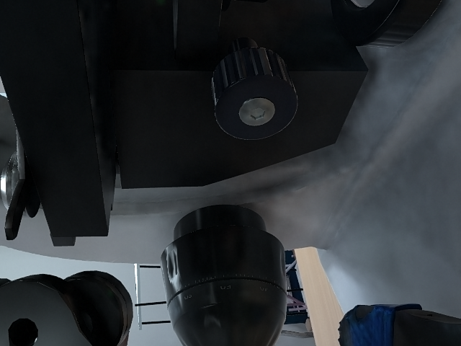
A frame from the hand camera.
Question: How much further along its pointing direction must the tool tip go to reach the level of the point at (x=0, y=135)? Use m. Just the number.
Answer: 0.043

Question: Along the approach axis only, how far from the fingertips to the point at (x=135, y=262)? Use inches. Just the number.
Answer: 2.6

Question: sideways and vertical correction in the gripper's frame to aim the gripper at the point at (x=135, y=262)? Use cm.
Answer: left by 5.3, up by 1.6

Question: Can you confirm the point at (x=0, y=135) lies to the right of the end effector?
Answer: No

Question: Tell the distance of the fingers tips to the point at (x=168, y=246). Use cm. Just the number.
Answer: 4.3

